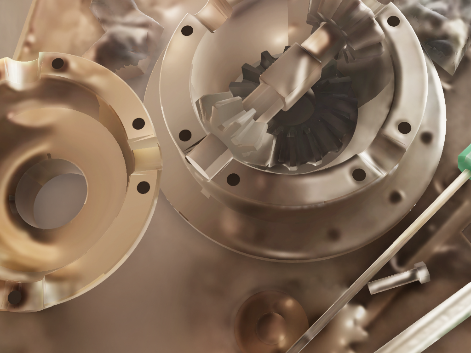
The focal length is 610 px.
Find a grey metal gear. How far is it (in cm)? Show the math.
Pixel: (360, 43)
Endpoints: (196, 169), (363, 3)
Span in the image = sqrt((363 - 196)^2 + (169 - 3)^2) = 235 px
Real span ≈ 14.4 cm
Depth = focal length * real span / span in the image = 610 * 14.4 / 235 = 37.4 cm
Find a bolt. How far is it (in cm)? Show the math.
Pixel: (392, 280)
Endpoints: (368, 288), (428, 270)
Span in the image = sqrt((428 - 368)^2 + (288 - 270)^2) = 63 px
Real span ≈ 4.0 cm
Depth = focal length * real span / span in the image = 610 * 4.0 / 63 = 38.7 cm
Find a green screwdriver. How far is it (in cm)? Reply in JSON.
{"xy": [406, 236], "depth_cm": 40.4}
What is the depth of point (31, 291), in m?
0.360
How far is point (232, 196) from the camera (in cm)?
37.1
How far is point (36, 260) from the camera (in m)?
0.393
